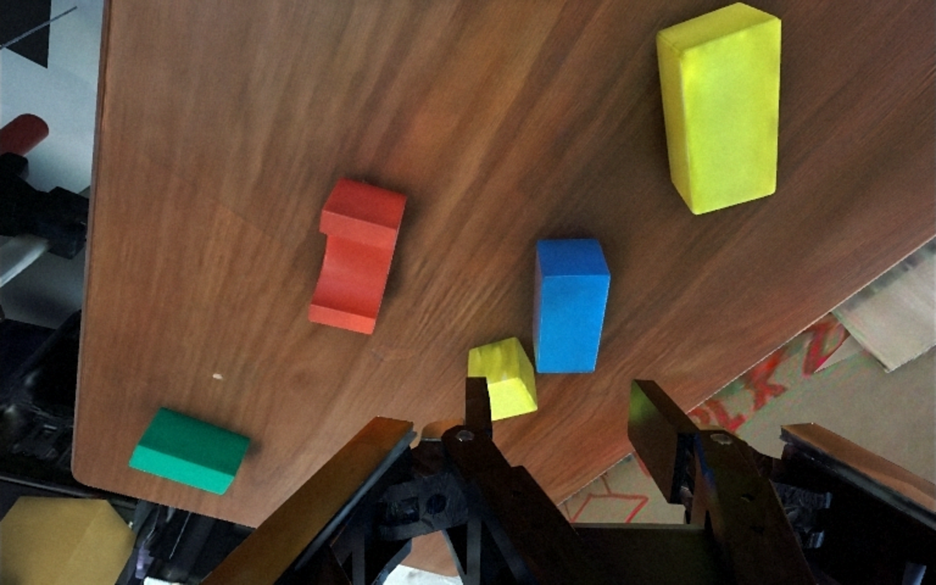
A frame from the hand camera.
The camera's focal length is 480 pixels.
For the fingers to point straight at the surface at (867, 211), how much horizontal and vertical travel is needed?
=> 14.3 centimetres to the right, 6.1 centimetres up
For the fingers to point straight at the long yellow block at (711, 79), how much horizontal and vertical travel is needed?
=> 4.5 centimetres to the right, 10.4 centimetres up
For the fingers to point straight at the blue rectangular block at (579, 312), how much horizontal and vertical travel is needed?
=> 1.9 centimetres to the right, 1.8 centimetres up
For the fingers to point straight at the green rectangular block at (179, 435), how much horizontal and vertical travel is needed?
=> 21.2 centimetres to the left, 8.1 centimetres down
For the fingers to point straight at the surface at (595, 340), how much horizontal and vertical travel is needed?
=> 2.8 centimetres to the right, 0.2 centimetres up
For the fingers to point straight at the surface at (679, 510), how much horizontal and vertical travel is needed?
=> 10.6 centimetres to the right, 13.3 centimetres down
remaining end effector advance to the green rectangular block at (179, 435)?
=> 12.2 centimetres
